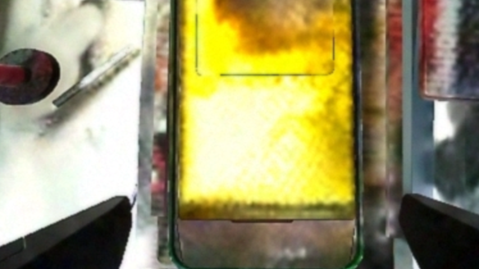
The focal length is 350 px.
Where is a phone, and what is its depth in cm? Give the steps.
Position in the image: (286, 7)
Edge pixels: (170, 59), (359, 59)
Size in the image = 359 - 170 = 189 px
True size ~ 7.0 cm
Depth = focal length * true size / size in the image = 350 * 7.0 / 189 = 13.0 cm
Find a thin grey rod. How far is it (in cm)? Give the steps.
Position in the image: (87, 77)
Edge pixels: (54, 104), (132, 46)
Size in the image = sqrt((132 - 54)**2 + (104 - 46)**2) = 97 px
True size ~ 5.7 cm
Depth = focal length * true size / size in the image = 350 * 5.7 / 97 = 20.6 cm
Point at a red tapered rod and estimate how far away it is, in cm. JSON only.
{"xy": [23, 82], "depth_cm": 19.6}
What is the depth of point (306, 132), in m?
0.124
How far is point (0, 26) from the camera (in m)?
0.210
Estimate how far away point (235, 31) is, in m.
0.126
